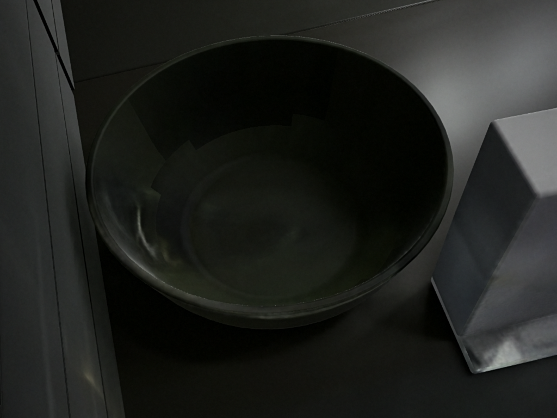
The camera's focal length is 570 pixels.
- how far apart the surface at [272, 62] and the dark green bowl @ [218, 146]
(in m) Answer in JSON.
- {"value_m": 0.055}
- What is the distance between the camera and the surface at [272, 62] (m)? Answer in JSON.
- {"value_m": 0.308}
- Let me know the depth of the dark green bowl @ [218, 146]. (in m) Answer in JSON.
- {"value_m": 0.322}
- Tell me the distance from the viewpoint to the surface at [182, 151]. (in m) Answer in JSON.
- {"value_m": 0.312}
